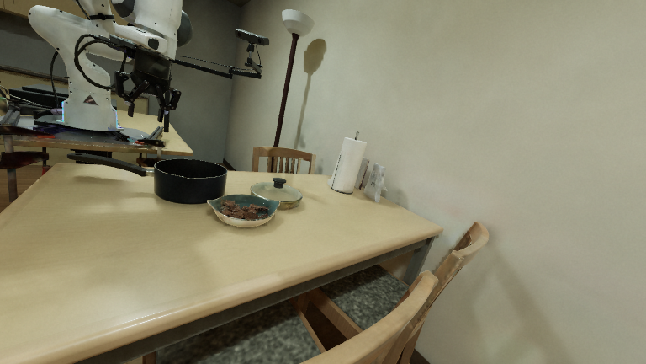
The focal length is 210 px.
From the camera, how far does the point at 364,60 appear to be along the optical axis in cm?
138.2

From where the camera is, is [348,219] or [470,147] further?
[470,147]

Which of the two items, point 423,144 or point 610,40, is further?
point 423,144

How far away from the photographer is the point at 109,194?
59.4 cm

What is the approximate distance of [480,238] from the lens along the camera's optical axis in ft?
2.17

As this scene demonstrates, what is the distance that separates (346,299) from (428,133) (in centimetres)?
87.7

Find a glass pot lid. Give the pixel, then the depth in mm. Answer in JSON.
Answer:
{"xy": [277, 190], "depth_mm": 795}

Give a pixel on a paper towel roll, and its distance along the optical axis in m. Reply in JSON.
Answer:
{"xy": [349, 171], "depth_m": 1.094}

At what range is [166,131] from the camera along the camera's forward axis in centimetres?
128.6

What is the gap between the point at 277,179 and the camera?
0.81 m

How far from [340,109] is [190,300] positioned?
4.753 feet

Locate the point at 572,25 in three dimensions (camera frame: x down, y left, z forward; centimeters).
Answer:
(-53.0, -84.7, 71.3)

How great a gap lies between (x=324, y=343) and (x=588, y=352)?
1.01 metres

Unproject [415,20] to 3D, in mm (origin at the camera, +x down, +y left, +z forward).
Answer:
(-864, -494, 1127)

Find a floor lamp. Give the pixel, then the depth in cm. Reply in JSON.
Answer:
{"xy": [298, 19], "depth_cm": 151.6}

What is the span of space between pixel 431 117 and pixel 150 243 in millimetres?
1193

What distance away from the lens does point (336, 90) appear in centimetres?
157.9

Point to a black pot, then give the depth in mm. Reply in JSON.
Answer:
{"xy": [202, 180], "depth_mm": 630}

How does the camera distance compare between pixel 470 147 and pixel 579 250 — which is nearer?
pixel 579 250

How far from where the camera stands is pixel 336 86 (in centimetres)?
157.9

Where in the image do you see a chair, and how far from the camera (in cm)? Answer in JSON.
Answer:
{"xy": [311, 157], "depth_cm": 155.7}

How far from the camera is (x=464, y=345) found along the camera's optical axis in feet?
3.10
